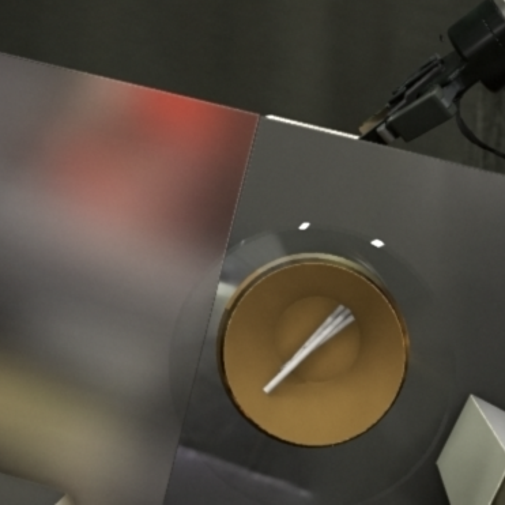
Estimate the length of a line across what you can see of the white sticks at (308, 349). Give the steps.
Actual size: about 6.9 cm
Endpoints: (265, 392), (349, 309)
Apparent size = sqrt((349 - 265)^2 + (392 - 309)^2) = 118 px
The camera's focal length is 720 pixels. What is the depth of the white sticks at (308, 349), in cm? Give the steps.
Depth = focal length * actual size / apparent size = 720 * 6.9 / 118 = 42.1 cm
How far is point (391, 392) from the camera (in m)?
0.392
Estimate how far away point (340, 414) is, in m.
0.406
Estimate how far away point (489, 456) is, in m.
0.471
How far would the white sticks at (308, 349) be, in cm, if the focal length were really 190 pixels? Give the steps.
Depth = focal length * actual size / apparent size = 190 * 6.9 / 118 = 11.1 cm
